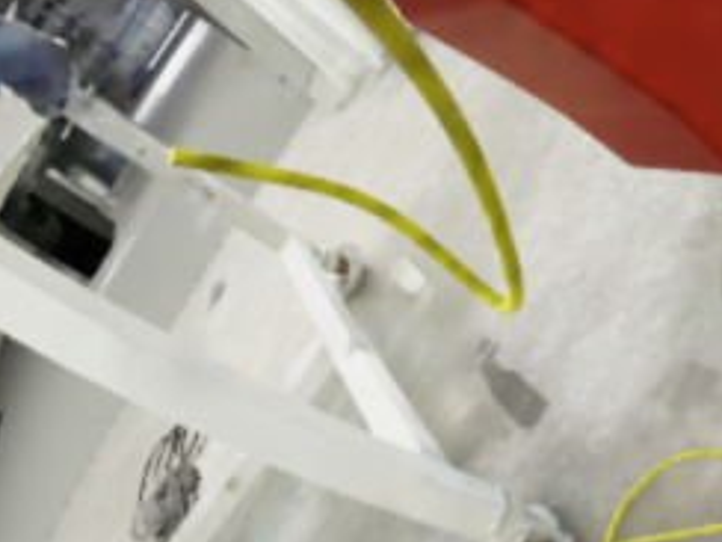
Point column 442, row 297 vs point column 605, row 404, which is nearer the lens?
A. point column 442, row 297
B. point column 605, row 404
B
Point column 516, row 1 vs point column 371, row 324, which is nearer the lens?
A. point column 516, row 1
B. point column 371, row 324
A
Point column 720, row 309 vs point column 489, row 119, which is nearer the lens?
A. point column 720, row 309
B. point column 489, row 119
A
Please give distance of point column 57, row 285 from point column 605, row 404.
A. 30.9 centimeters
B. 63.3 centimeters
B
